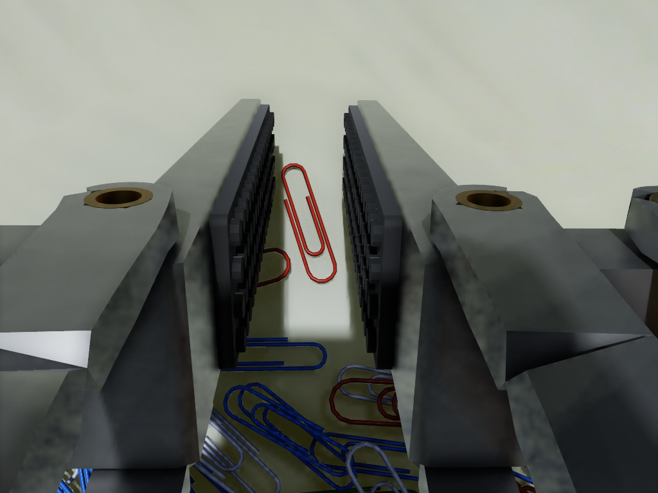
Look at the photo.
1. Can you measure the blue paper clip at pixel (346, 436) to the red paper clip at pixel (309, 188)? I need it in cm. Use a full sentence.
The 3D distance between the blue paper clip at pixel (346, 436) and the red paper clip at pixel (309, 188) comes to 5.9 cm.
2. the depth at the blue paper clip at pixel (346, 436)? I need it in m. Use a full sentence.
Relative to the camera, the blue paper clip at pixel (346, 436) sits at a depth of 0.135 m.
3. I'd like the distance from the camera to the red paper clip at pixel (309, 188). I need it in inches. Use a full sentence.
The red paper clip at pixel (309, 188) has a depth from the camera of 6.0 in.
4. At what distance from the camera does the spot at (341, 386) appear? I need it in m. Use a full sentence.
Looking through the camera, the spot at (341, 386) is about 0.137 m away.
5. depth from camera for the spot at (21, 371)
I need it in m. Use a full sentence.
The spot at (21, 371) lies at roughly 0.030 m from the camera.
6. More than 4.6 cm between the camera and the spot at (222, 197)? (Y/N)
Y.
